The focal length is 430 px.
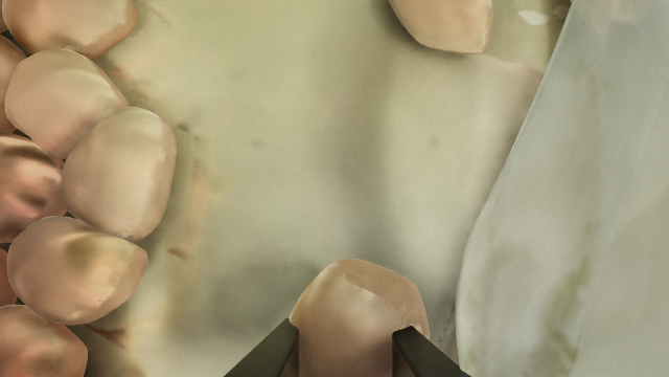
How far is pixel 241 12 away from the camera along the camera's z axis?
0.164 metres

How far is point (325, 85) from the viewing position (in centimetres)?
16.2

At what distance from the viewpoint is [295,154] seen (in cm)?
15.4

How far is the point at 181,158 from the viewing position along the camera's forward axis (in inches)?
5.78

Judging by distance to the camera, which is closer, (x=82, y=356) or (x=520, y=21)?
(x=82, y=356)

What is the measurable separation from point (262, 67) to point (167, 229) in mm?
67

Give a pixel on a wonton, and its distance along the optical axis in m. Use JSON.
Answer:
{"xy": [111, 184], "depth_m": 0.121}

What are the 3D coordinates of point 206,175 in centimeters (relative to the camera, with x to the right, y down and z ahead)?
(-4.3, -0.4, 14.7)

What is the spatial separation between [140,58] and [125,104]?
1.05 inches

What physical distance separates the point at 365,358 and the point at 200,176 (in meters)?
0.083

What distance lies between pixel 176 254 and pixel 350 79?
88mm

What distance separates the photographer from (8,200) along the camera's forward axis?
0.384 feet

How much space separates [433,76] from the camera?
6.69 inches

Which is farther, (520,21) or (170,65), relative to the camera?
(520,21)

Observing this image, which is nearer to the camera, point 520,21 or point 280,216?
point 280,216

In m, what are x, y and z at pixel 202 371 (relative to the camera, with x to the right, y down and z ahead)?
(-0.040, 0.055, 0.132)

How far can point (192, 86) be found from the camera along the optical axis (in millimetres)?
154

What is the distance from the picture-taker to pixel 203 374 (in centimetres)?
13.2
